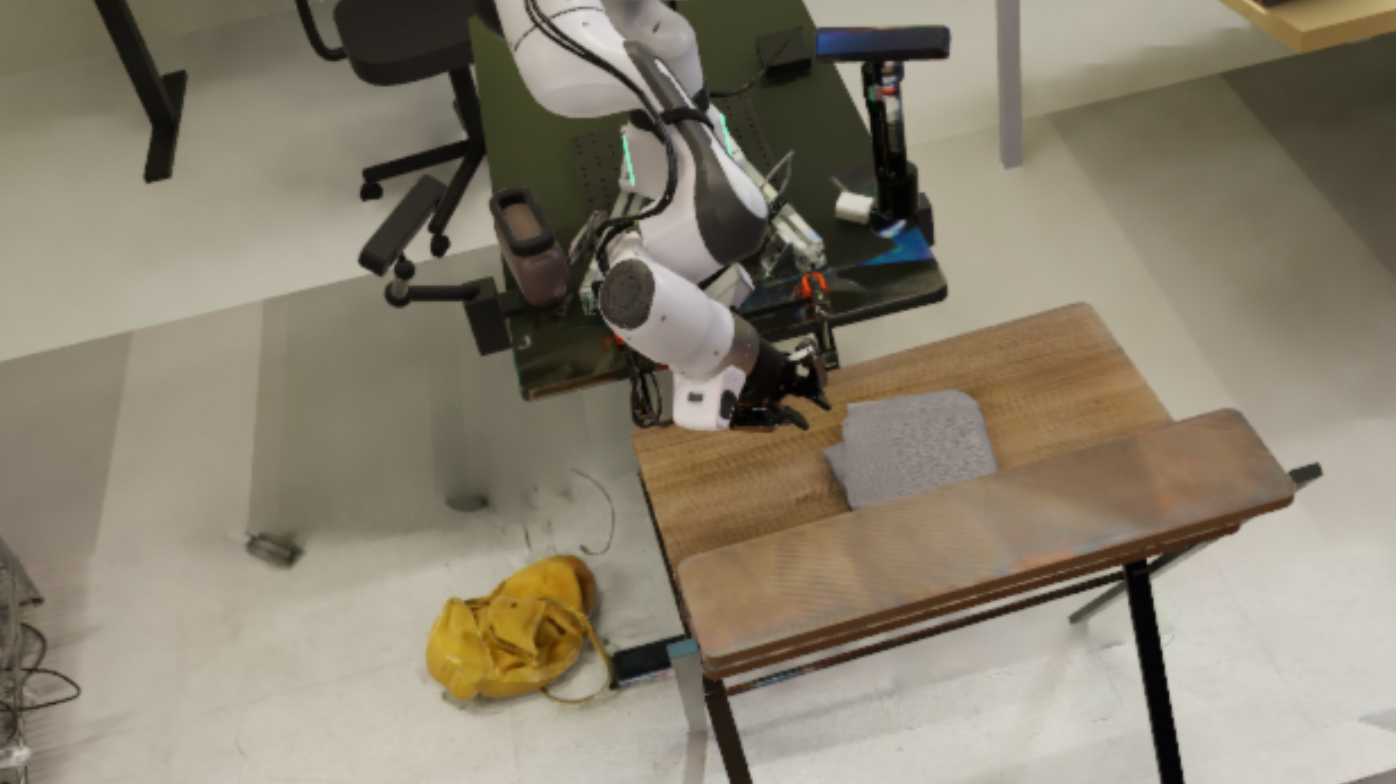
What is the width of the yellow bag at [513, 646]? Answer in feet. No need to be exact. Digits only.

1

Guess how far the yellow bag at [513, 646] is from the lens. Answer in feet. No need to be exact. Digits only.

9

